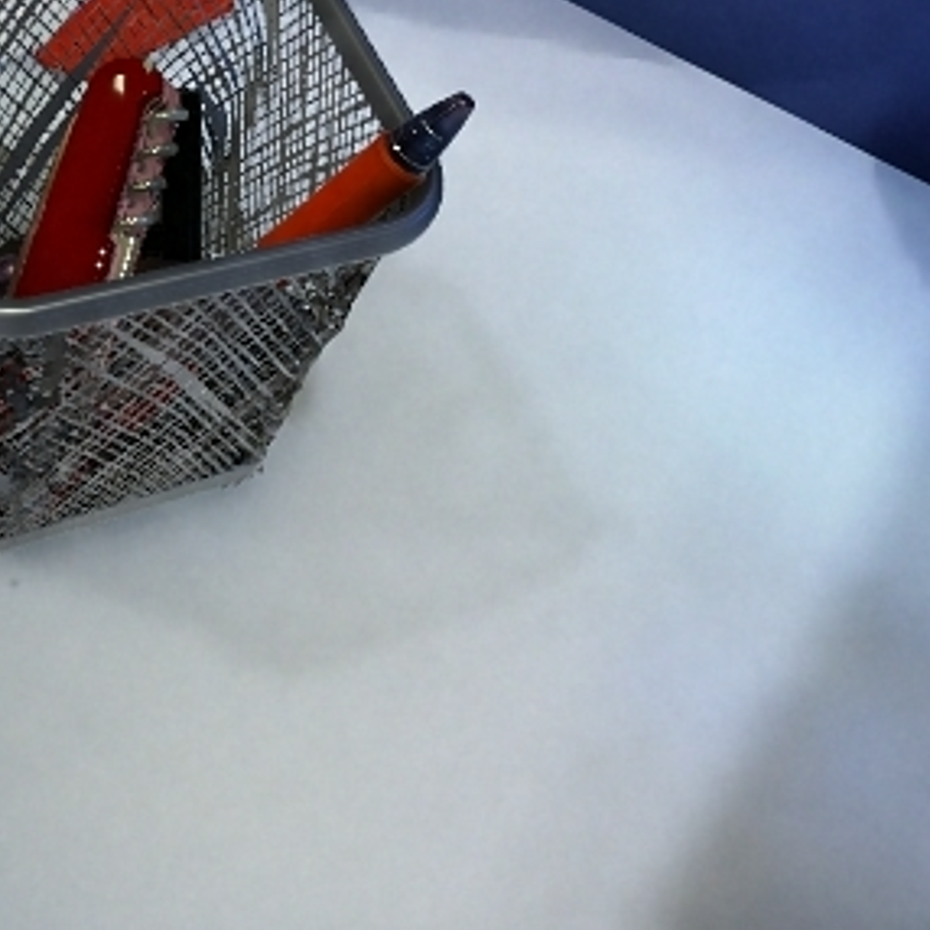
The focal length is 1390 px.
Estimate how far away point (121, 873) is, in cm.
27.5
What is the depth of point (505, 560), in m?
0.343
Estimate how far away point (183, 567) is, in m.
0.317
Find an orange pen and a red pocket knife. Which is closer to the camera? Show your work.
Orange pen: at (375, 180), depth ≈ 24.9 cm
Red pocket knife: at (131, 147), depth ≈ 29.5 cm
Compare the depths: 24.9 < 29.5
Closer: orange pen
